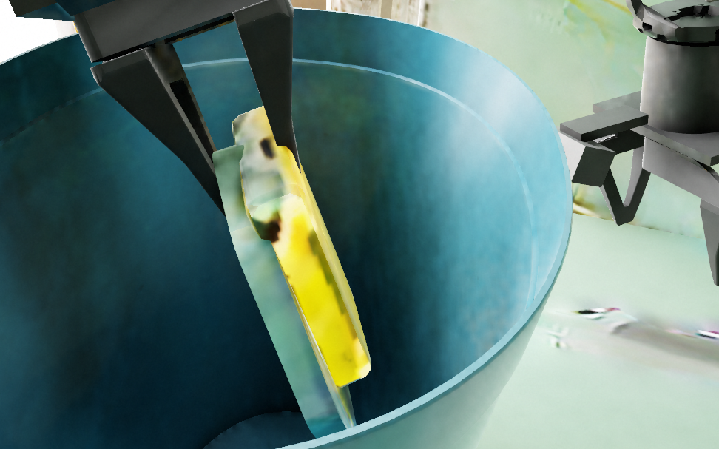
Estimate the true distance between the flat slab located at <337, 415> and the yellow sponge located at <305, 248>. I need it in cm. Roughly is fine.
7 centimetres.
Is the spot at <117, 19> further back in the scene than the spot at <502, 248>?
No.
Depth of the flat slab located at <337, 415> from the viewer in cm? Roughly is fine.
28 centimetres.
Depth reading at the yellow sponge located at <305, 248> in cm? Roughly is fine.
26 centimetres.
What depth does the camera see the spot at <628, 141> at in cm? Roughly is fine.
49 centimetres.
